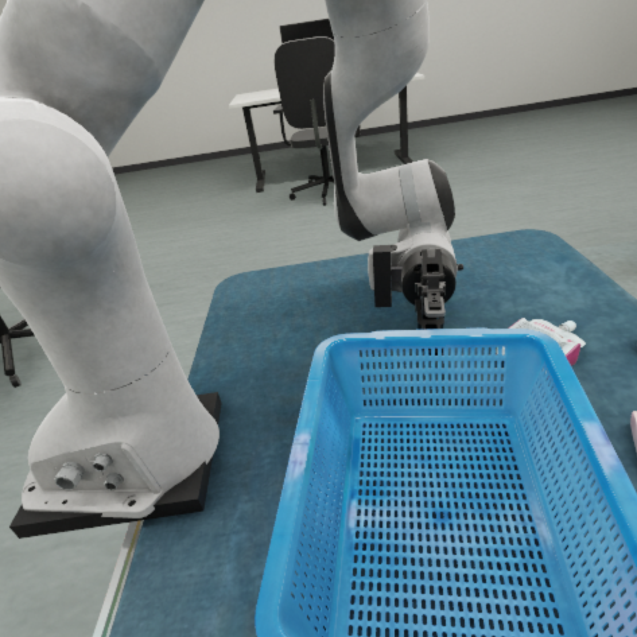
Give the depth of point (484, 240) relative to the camera. 95.9 cm
Identify the one closer to the camera: point (636, 509) or point (42, 570). Point (636, 509)
Please tell me the depth of the blue basket at (280, 616) as seen from the camera. 29.2 cm
How much distance separates the camera from point (628, 415)? 51.7 cm
Compare point (488, 599) with point (362, 299): which one is closer to the camera? Point (488, 599)
Along the viewing direction, how far away is point (183, 333)? 223.8 cm
